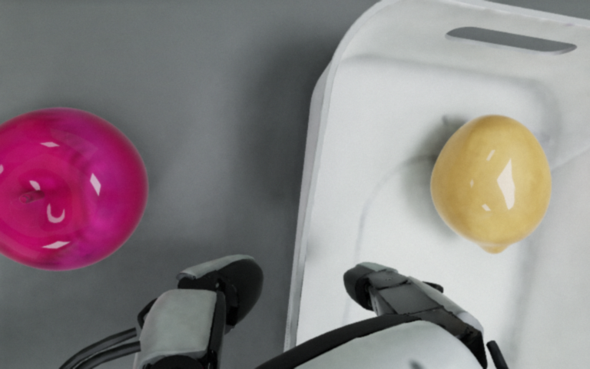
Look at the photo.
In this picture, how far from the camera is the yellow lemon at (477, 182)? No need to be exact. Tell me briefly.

I'd say 22 cm.

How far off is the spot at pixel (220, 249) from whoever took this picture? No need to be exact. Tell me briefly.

It's 26 cm away.

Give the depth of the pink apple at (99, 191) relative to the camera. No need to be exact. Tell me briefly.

That's 17 cm.

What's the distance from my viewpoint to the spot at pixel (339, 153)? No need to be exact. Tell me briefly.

I'd say 26 cm.

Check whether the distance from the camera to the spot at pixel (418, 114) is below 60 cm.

yes

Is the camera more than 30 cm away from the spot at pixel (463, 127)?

no

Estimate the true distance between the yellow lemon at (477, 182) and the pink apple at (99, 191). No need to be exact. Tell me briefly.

The distance is about 19 cm.

